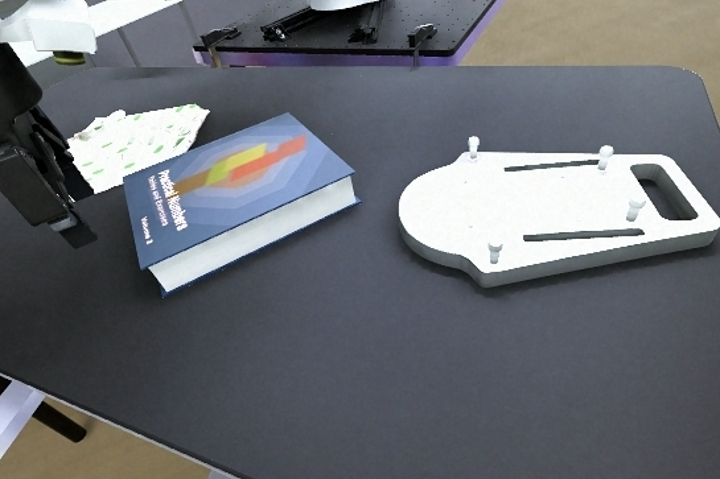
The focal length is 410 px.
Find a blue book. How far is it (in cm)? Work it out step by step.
Pixel: (216, 206)
Endpoints: (134, 241), (328, 148)
Size in the image = √((328 - 134)² + (241 - 148)²) = 215 px
Physical size ≈ 23.4 cm
Distance from the camera = focal length · physical size / size in the image = 410 · 23.4 / 215 = 44.6 cm
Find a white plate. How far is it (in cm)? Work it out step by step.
Pixel: (568, 228)
Endpoints: (400, 227), (684, 173)
Size in the image = √((684 - 400)² + (227 - 173)²) = 289 px
Physical size ≈ 28.3 cm
Distance from the camera = focal length · physical size / size in the image = 410 · 28.3 / 289 = 40.1 cm
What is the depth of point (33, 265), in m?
0.492
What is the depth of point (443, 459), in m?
0.272
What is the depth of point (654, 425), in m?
0.268
